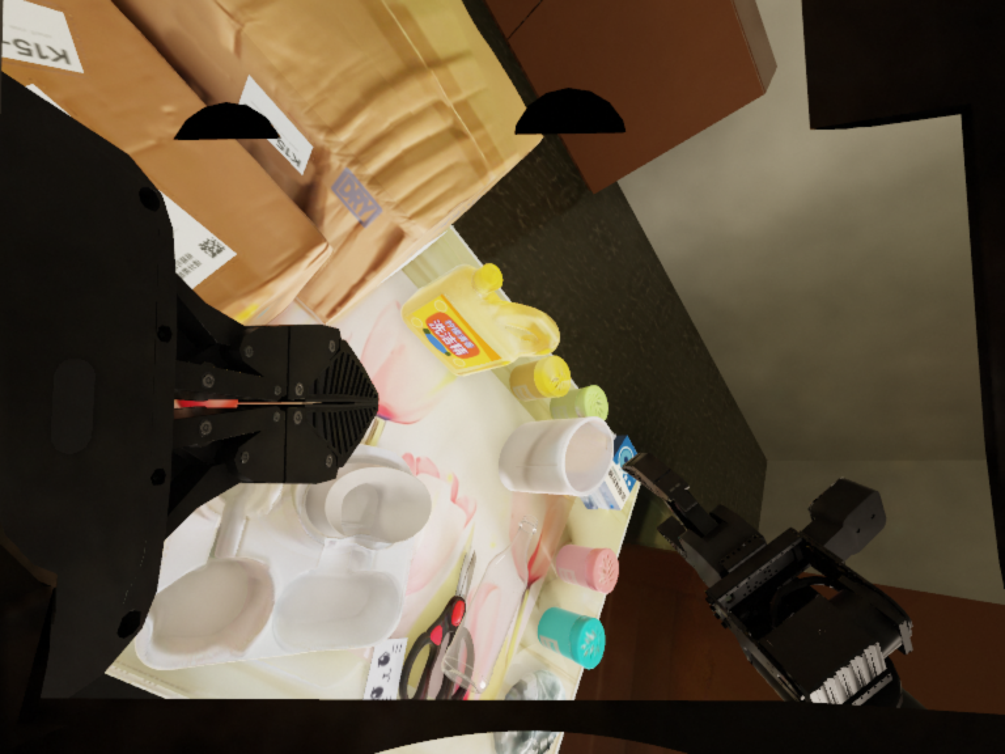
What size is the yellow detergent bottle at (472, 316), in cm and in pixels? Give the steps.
True size ≈ 13.8 cm
Edge pixels: (435, 279), (516, 359)
Apparent size = √((516 − 435)² + (359 − 279)²) = 114 px
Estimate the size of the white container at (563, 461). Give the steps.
True size ≈ 16.5 cm
Edge pixels: (499, 456), (613, 456)
Apparent size = 613 − 499 = 114 px
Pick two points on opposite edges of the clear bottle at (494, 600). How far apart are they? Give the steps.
True size ≈ 5.6 cm
Edge pixels: (475, 593), (516, 609)
Apparent size = √((516 − 475)² + (609 − 593)²) = 44 px
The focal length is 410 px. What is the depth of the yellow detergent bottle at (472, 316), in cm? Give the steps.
Depth = focal length × true size / apparent size = 410 × 13.8 / 114 = 49.6 cm
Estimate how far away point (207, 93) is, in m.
0.311
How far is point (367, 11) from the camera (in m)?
0.321
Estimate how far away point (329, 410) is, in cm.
15.7
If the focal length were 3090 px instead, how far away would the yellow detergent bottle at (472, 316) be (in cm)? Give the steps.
Depth = focal length × true size / apparent size = 3090 × 13.8 / 114 = 374.1 cm
